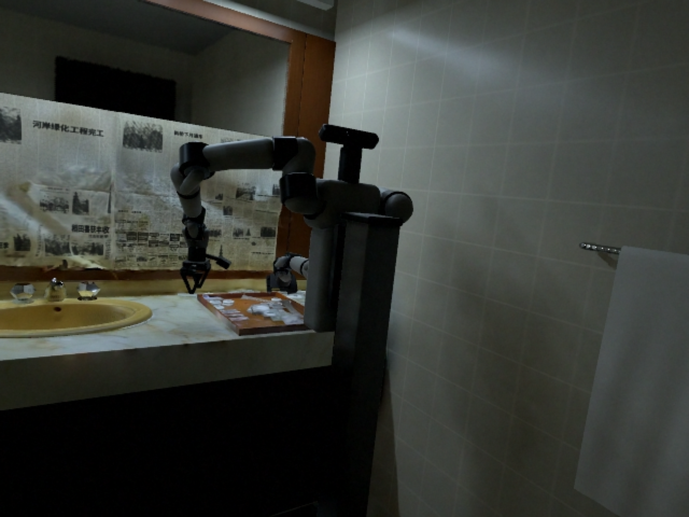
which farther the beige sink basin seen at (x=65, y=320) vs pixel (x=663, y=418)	The beige sink basin seen at (x=65, y=320)
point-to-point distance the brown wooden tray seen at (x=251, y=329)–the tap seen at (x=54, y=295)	0.69 m
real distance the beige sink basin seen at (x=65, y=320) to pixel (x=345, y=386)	1.03 m
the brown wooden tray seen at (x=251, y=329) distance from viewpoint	1.51 m
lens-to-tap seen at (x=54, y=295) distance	1.58 m
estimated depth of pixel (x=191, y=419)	1.53 m
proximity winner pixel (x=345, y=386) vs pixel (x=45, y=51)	Pixel (x=345, y=386)
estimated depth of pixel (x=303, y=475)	1.82 m
